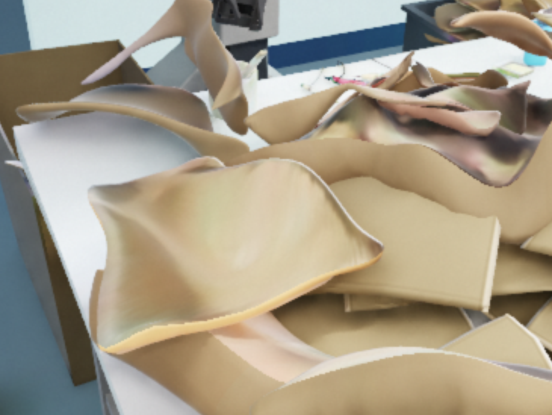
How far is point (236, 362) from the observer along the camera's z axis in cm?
82.4

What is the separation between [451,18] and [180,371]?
1.921 m

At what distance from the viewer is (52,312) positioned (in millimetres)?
1898

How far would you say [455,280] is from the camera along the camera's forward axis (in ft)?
2.987

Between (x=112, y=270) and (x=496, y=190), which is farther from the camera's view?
(x=496, y=190)

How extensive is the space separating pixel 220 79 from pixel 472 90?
0.406 metres

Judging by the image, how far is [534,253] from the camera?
0.985 metres

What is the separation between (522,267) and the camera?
955 mm

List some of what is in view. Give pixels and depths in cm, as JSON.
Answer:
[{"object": "brown curved sheet", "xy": [198, 131], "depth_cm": 129.6}]

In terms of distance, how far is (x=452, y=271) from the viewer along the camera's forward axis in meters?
0.917

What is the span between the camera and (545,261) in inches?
37.97

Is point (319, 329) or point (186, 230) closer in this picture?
point (319, 329)

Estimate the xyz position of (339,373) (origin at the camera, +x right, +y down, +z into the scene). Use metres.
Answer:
(0.054, 0.142, 0.699)

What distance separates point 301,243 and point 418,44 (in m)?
1.838

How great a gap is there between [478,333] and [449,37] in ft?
5.694

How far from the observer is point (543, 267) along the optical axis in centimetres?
95.2

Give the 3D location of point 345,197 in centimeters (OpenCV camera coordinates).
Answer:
(9.1, -1.3, 106.8)

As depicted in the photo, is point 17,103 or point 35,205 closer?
point 35,205
